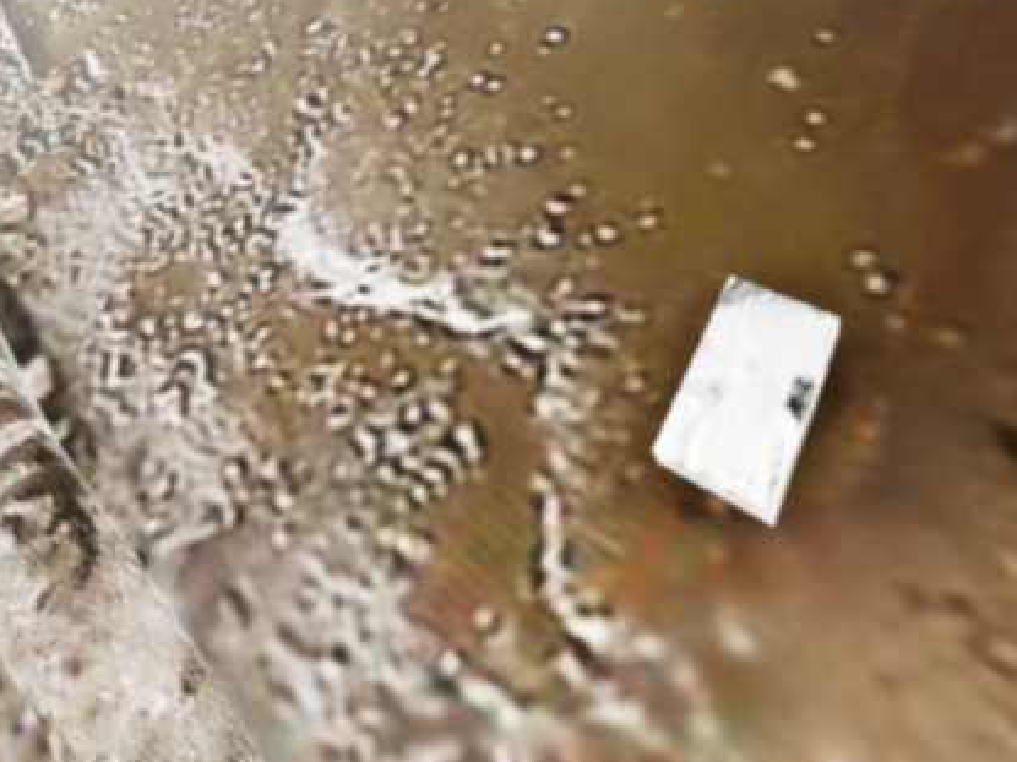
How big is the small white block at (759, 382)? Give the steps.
Actual span ≈ 3.4 cm
Edge pixels: (711, 492), (795, 301)
Span in pixels = √((795 − 711)² + (492 − 301)²) = 209 px
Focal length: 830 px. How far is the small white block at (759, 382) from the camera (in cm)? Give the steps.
Distance from the camera = focal length × actual span / span in pixels = 830 × 3.4 / 209 = 13.5 cm
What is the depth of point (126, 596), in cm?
15.8
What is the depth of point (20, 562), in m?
0.165
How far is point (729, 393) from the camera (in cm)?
13.0
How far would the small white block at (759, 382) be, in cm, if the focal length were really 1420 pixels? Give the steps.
Distance from the camera = focal length × actual span / span in pixels = 1420 × 3.4 / 209 = 23.1 cm
